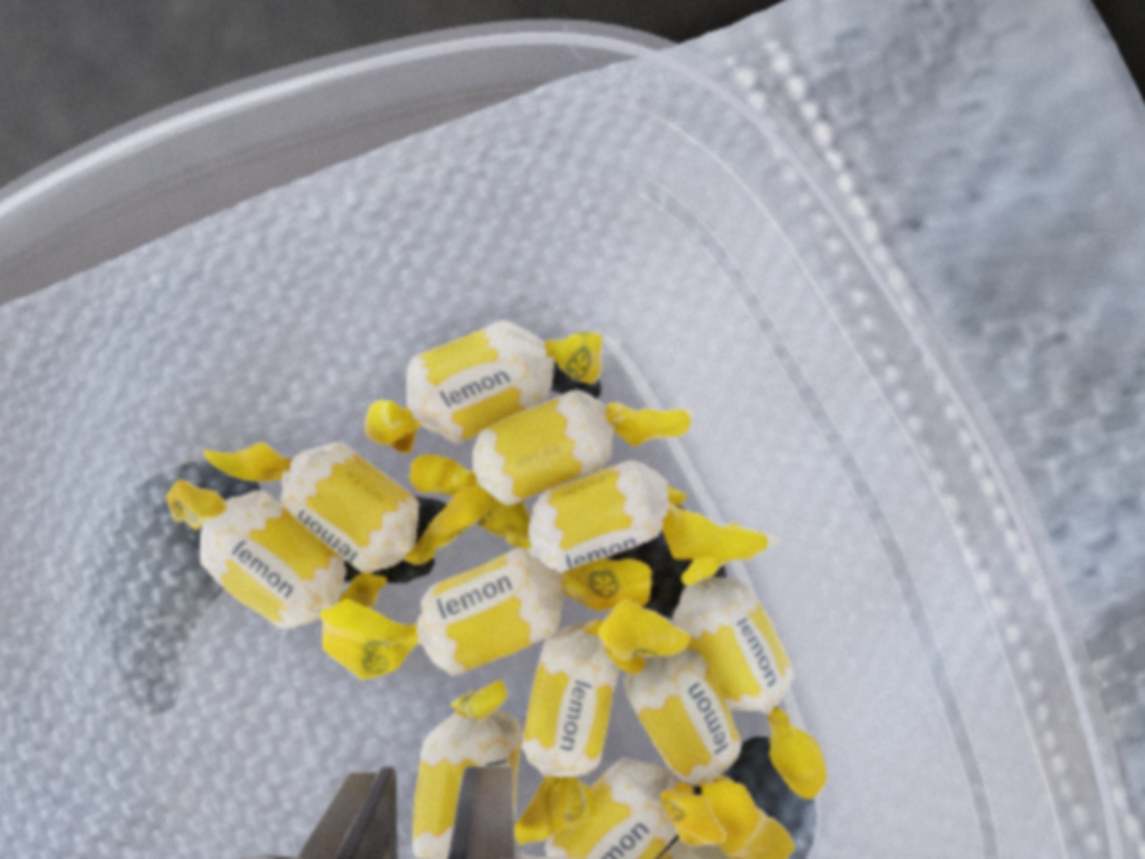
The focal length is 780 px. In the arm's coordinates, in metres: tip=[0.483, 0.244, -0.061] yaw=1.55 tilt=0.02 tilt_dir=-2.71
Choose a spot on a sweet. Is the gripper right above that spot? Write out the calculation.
Sweet: at (589, 505)
Going straight down, the gripper lands at: (447, 790)
Gap right in the image ≈ 0.025 m
Gap up in the image ≈ 0.051 m
Image right, in the arm's axes = (cos(yaw), sin(yaw)) = (cos(1.55), sin(1.55)) = (0.021, 1.000)
Image up, in the arm's axes = (-sin(yaw), cos(yaw)) = (-1.000, 0.021)
Move = gap right · image right + gap up · image up = 0.025 · (0.021, 1.000) + 0.051 · (-1.000, 0.021) = (-0.050, 0.026) m
New position = tip + move = (0.483, 0.244) + (-0.050, 0.026) = (0.433, 0.270) m
Length of the move = √((-0.050)² + 0.026²) = 0.056 m
Lined up (within 0.02 m)? 0.056 ≥ 0.02, so no
